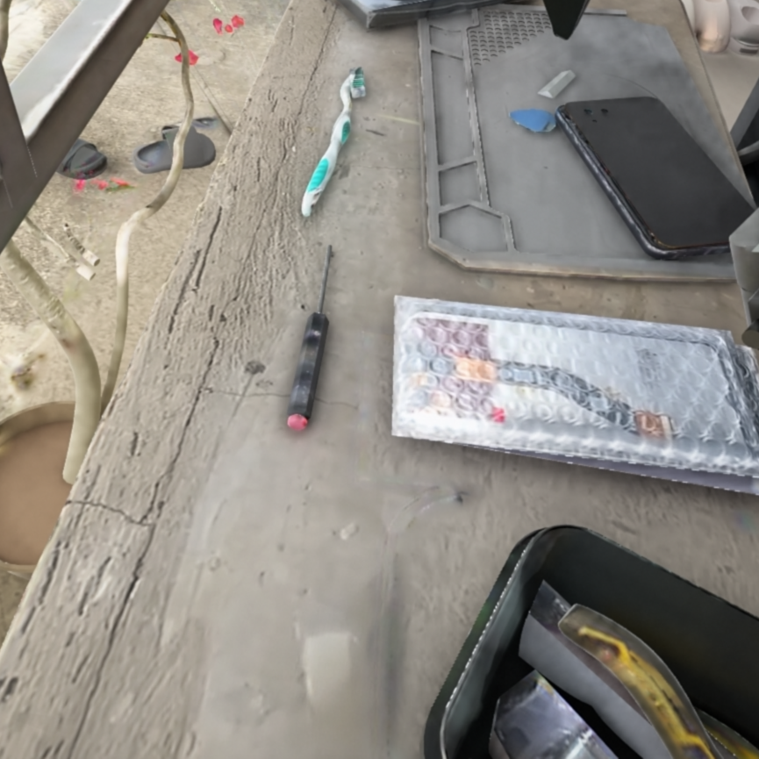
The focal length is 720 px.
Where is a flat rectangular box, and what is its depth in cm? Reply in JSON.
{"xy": [366, 10], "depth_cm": 63.4}
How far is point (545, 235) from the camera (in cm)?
46.5
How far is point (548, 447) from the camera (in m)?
0.334
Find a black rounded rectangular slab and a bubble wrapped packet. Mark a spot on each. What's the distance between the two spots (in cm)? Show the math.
Black rounded rectangular slab: pixel (645, 136), depth ~ 52.2 cm
Bubble wrapped packet: pixel (620, 405), depth ~ 34.6 cm
Gap in the image plane ~ 20.1 cm
Depth gap = 52.2 - 34.6 = 17.6 cm
Distance = sqrt(gap in the image plane**2 + depth gap**2) = sqrt(20.1**2 + 17.6**2) = 26.7 cm
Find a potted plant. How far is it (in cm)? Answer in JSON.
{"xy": [20, 469], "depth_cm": 104.6}
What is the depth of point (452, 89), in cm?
57.8
